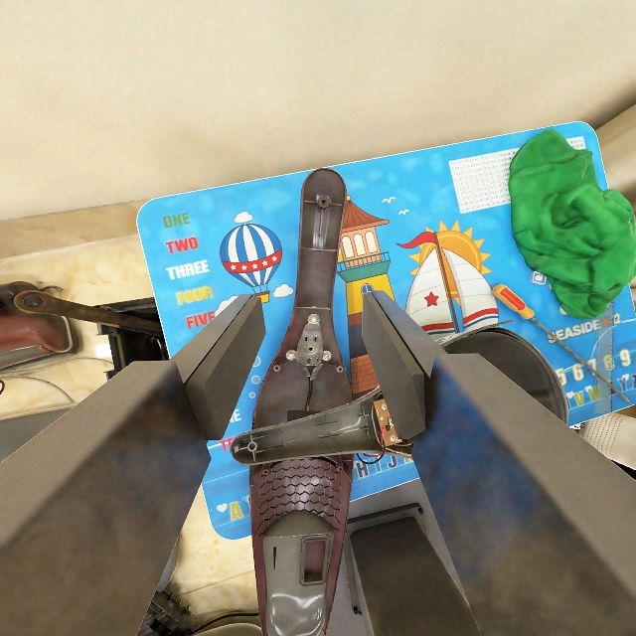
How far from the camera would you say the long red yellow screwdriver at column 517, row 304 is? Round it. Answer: 28cm
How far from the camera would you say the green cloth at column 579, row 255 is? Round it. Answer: 26cm
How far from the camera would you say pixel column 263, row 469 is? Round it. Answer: 22cm
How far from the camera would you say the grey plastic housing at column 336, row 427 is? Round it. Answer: 20cm
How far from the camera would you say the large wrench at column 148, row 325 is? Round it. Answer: 40cm
